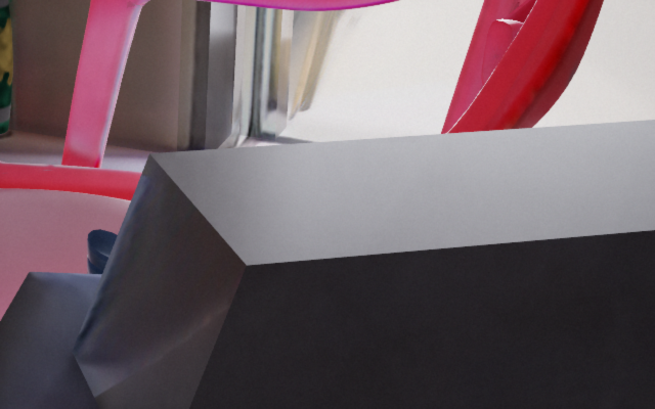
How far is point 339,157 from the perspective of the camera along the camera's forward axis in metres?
0.364

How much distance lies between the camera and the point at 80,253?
2.364 feet

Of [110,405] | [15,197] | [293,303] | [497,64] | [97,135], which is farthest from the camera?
[97,135]

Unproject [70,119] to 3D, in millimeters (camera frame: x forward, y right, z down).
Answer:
(1407, -217, -72)

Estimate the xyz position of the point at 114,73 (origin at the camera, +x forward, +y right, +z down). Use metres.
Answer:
(1.392, -0.178, -0.110)

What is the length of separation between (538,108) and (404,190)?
577mm

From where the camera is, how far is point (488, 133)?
38.0 centimetres

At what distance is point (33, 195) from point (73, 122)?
637mm

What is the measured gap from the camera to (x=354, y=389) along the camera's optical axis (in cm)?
32.1

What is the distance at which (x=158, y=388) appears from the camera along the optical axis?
1.077ft

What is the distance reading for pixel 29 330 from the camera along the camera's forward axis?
37.9cm

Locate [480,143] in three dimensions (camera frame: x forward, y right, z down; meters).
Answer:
(0.373, 0.034, -0.014)

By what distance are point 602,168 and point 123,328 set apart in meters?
0.108

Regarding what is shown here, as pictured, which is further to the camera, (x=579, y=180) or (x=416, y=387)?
(x=579, y=180)

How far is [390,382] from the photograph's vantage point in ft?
1.058

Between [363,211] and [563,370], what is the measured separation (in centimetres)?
5.1

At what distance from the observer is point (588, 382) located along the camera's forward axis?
332 mm

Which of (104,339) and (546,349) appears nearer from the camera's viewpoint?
(546,349)

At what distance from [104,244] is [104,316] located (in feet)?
0.286

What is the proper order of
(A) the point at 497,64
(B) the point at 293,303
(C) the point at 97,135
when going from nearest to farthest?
(B) the point at 293,303
(A) the point at 497,64
(C) the point at 97,135

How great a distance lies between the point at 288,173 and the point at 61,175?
1.886 ft

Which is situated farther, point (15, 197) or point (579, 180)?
point (15, 197)

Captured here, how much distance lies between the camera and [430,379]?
0.324 meters
